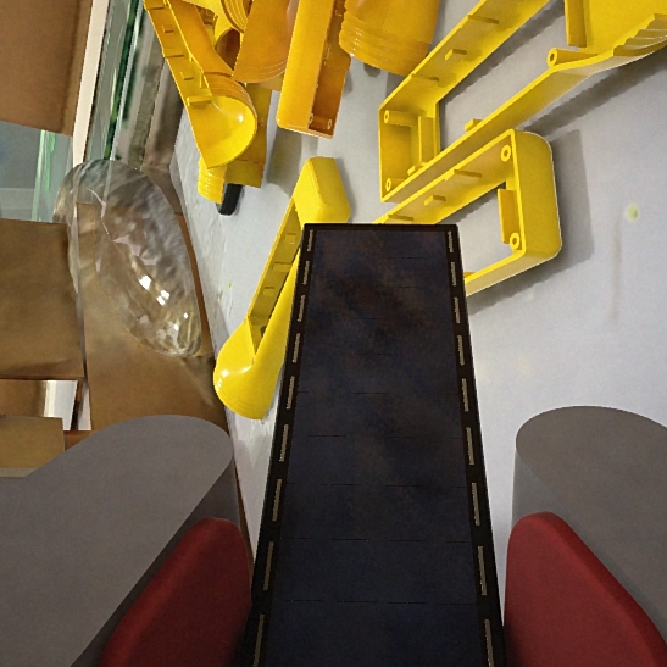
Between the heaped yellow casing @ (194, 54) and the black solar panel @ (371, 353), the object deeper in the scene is the heaped yellow casing.
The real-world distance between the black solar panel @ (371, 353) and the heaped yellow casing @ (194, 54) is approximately 34.8 centimeters.
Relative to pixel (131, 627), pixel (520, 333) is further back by 20.2 centimeters.
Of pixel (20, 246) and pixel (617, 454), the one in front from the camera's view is pixel (617, 454).
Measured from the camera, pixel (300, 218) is 43.0 centimeters away.
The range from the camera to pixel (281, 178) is 51.1 centimeters.
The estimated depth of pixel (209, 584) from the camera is 9.3 centimeters.
